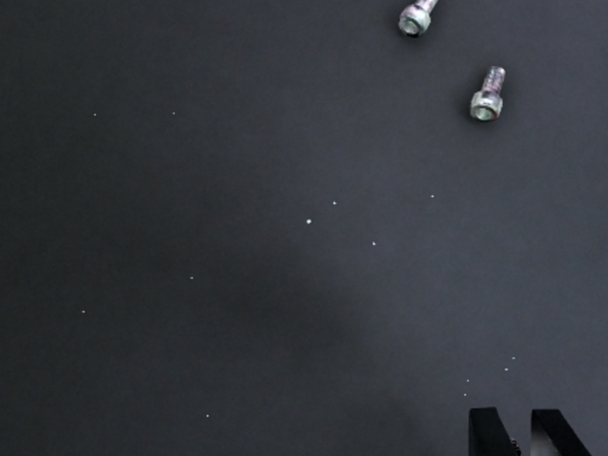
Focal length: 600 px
> how far away is the bolt at (421, 10) from the camera in this shot
Answer in a sentence.
Its depth is about 259 millimeters.
> Tell me how far into the scene the surface at (11, 401) sits, measured from the camera. Answer in a sentence.
It's about 242 millimeters away.
> Depth estimate for the surface at (300, 173), please. Tell me briefly.
257 millimeters or so.
> depth of the surface at (429, 193)
Tell me briefly.
About 247 millimeters.
> What's the depth of the surface at (13, 451) in this frame? Answer in a sentence.
It's 236 millimeters away.
> The surface at (358, 65) is how far from the bolt at (421, 10)? Tell me briefly.
Around 36 millimeters, point to point.
> Tell me the distance from the viewpoint to the surface at (123, 220). Answer in a sentence.
It's about 259 millimeters away.
